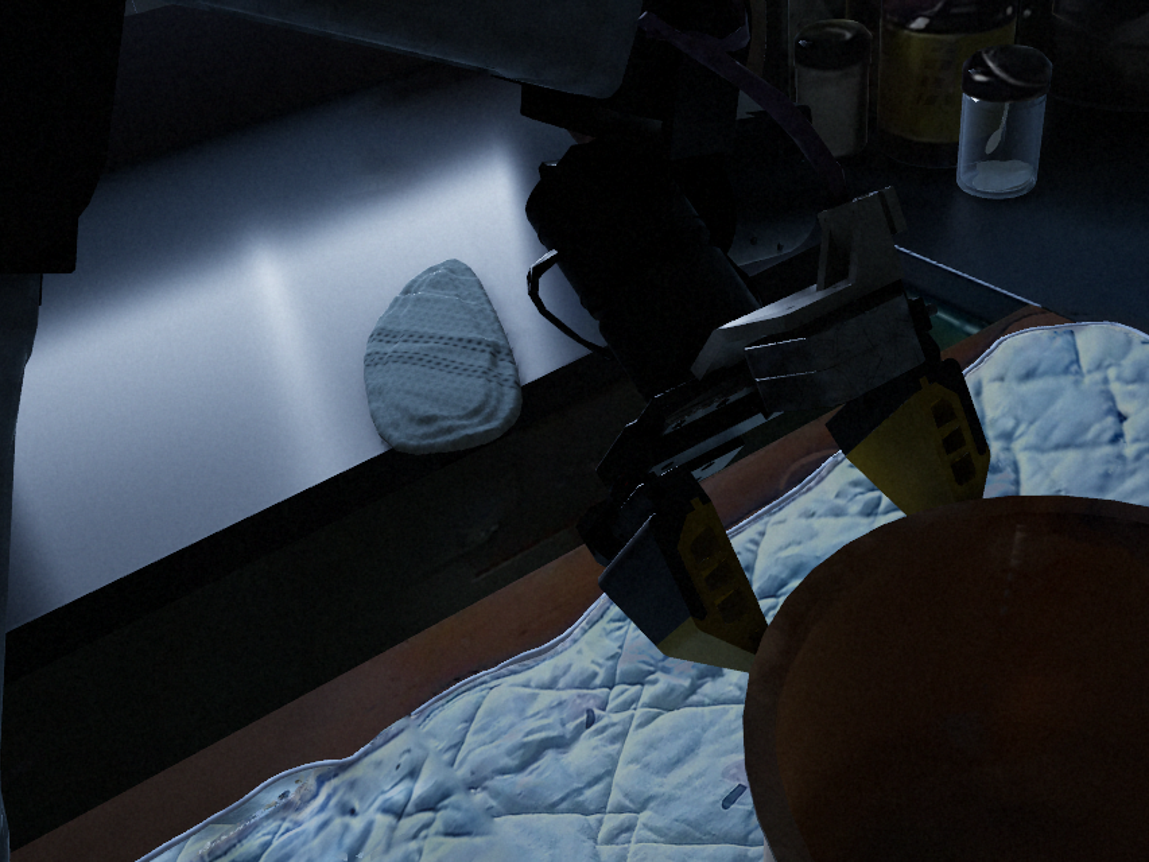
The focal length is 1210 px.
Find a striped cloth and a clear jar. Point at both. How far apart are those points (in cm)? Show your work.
Striped cloth: at (450, 404), depth ≈ 83.6 cm
Clear jar: at (1004, 109), depth ≈ 98.7 cm
Difference in the image plane ≈ 49.4 cm
Depth difference = 98.7 - 83.6 = 15.1 cm
Distance = √(difference in the image plane² + depth difference²) = √(49.4² + 15.1²) = 51.7 cm
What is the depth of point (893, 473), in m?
0.479
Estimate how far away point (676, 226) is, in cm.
45.3
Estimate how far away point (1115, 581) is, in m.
0.459
